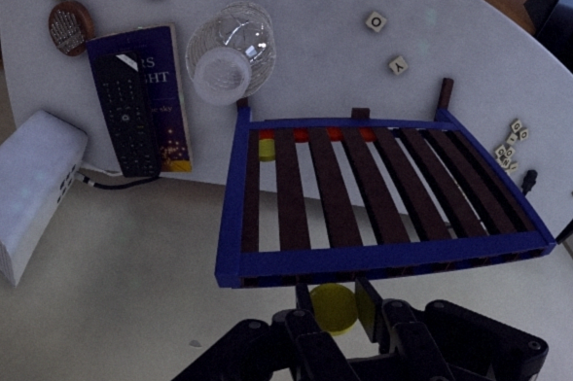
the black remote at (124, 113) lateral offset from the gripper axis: Left by 0.198 m.
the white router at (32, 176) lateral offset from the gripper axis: Left by 0.305 m.
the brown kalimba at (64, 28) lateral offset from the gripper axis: Left by 0.272 m.
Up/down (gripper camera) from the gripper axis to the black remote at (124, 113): Up.
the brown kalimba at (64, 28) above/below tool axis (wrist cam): Up by 0.247 m.
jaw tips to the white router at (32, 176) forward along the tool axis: 0.112 m.
